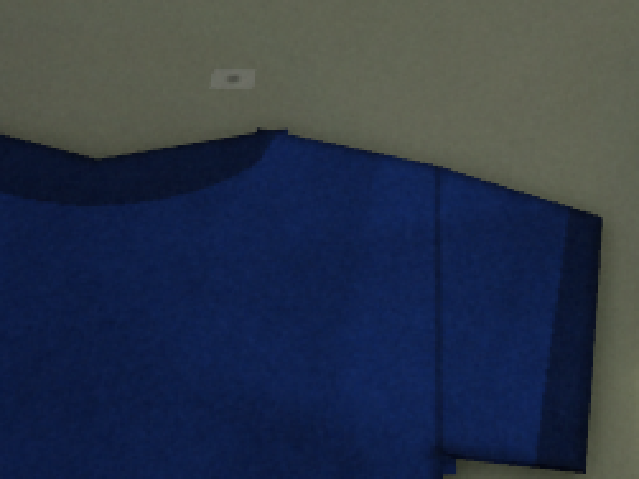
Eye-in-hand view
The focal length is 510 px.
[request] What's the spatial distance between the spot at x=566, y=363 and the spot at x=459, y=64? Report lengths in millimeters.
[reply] ~155 millimeters.
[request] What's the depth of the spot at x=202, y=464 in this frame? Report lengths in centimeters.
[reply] ~17 centimeters.
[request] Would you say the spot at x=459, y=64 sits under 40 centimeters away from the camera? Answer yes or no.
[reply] Yes.
